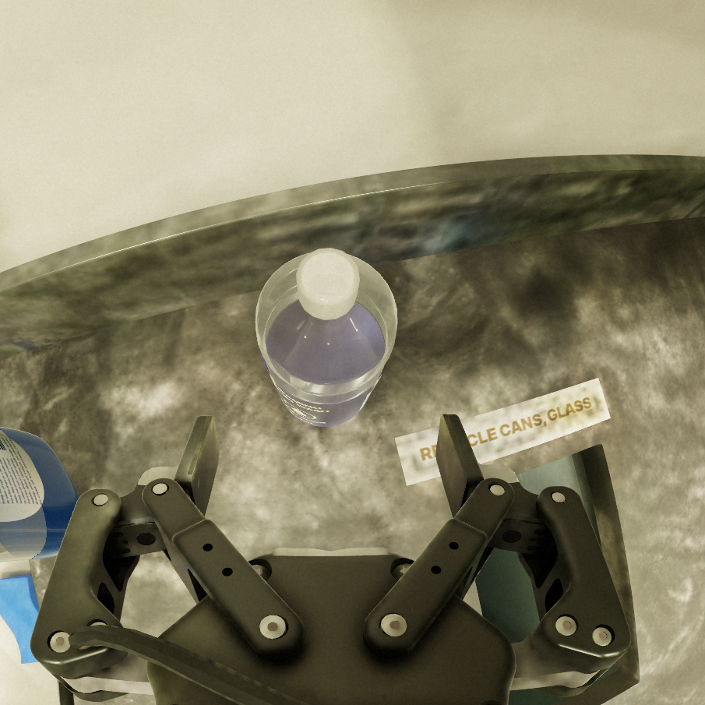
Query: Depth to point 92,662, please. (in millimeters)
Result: The distance between the lens and point 92,662 is 71 mm.
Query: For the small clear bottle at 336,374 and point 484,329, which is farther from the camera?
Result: Of the small clear bottle at 336,374 and point 484,329, the camera is farther from point 484,329.
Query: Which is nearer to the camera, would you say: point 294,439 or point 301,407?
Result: Point 294,439 and point 301,407 differ in depth, and the closer of them is point 301,407.
